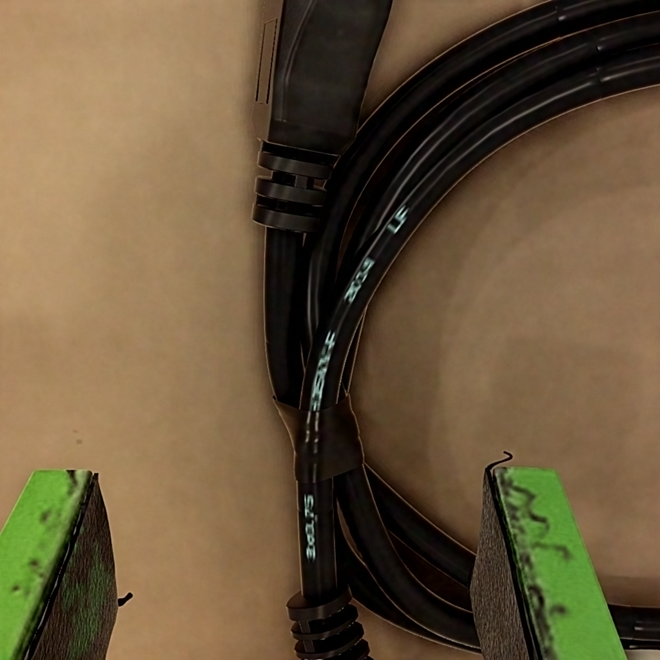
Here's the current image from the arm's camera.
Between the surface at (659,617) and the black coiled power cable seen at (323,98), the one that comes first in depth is the black coiled power cable seen at (323,98).
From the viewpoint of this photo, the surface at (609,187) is 14.9 centimeters away.
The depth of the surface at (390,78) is 14.4 centimeters.
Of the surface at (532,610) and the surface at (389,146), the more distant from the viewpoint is the surface at (389,146).
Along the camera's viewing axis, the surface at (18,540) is 8.2 centimeters out.
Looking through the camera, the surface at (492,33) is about 13.4 centimeters away.
